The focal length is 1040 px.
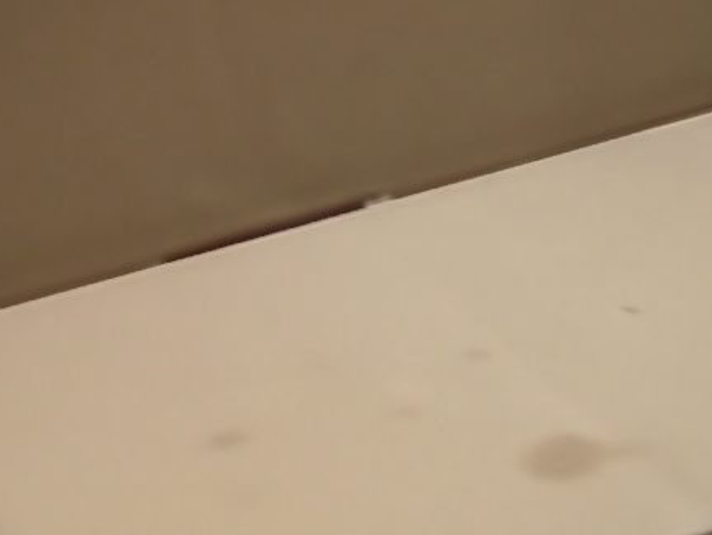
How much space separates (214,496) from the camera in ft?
0.597

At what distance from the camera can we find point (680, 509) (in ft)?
0.506

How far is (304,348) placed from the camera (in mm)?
232

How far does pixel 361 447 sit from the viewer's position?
0.188 meters

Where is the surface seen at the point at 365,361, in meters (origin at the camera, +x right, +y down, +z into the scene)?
(0.002, 0.020, 0.221)

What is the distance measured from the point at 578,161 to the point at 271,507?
188mm

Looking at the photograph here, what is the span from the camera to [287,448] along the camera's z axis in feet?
0.631

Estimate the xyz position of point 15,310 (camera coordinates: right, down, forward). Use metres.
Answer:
(-0.094, 0.012, 0.291)

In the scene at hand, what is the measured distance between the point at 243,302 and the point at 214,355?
1.16 inches

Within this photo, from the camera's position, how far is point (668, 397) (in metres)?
0.184

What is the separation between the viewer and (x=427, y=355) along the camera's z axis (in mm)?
218

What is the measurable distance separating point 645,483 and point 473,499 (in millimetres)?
27

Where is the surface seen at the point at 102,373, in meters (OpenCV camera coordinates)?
(-0.058, 0.024, 0.240)

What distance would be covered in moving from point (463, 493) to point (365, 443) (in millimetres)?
26

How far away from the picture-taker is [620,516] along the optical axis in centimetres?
15.5

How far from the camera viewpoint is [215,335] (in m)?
0.249

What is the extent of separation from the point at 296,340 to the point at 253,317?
21 mm
